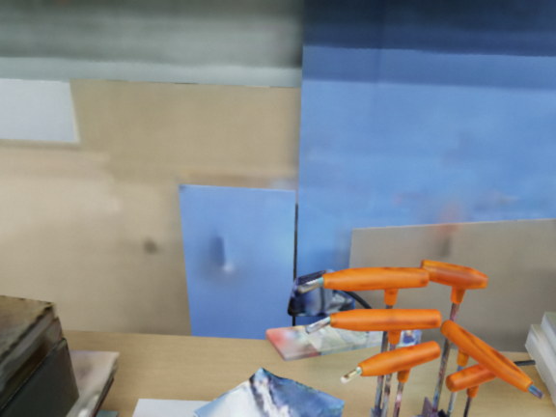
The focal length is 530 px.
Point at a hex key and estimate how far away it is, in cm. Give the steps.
Position in the image: (354, 277)
Edges: (300, 285), (409, 288)
Apparent size = sqrt((409 - 300)^2 + (288 - 285)^2) = 109 px
True size ≈ 9.3 cm
Distance = focal length * true size / apparent size = 530 * 9.3 / 109 = 45.2 cm
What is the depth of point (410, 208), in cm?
91.7
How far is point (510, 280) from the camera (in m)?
0.937
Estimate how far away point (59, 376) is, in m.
0.495
